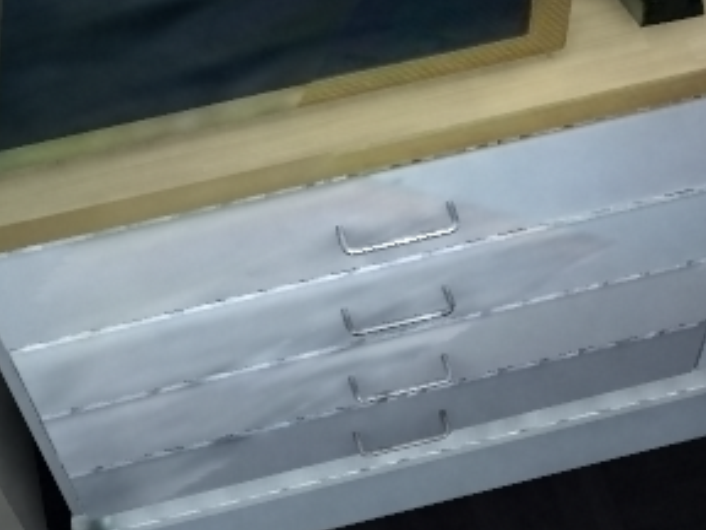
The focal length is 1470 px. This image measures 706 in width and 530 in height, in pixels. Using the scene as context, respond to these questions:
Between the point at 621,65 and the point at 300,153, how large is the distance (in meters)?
0.30

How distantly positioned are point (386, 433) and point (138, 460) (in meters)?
0.30

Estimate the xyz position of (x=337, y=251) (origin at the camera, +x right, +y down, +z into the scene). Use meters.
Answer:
(-0.015, -0.013, 1.412)

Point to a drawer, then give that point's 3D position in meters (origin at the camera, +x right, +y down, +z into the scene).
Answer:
(589,366), at (0.281, 0.121, 1.762)

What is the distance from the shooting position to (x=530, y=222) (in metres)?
1.46

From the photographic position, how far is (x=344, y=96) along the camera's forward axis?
1.30 meters

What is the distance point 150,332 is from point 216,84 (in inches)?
12.32

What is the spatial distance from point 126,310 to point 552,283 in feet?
1.51

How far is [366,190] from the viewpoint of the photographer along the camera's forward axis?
133.8 cm

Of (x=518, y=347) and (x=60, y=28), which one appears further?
(x=518, y=347)

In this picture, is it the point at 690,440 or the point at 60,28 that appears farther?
the point at 690,440

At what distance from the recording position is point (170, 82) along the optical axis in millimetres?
1225

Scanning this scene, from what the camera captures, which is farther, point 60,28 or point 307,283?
point 307,283

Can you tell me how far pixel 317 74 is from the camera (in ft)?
4.15

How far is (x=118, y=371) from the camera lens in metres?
1.50

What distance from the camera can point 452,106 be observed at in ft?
4.26

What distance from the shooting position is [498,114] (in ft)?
4.24

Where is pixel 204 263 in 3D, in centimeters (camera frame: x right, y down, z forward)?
(-13.9, -0.1, 137.2)
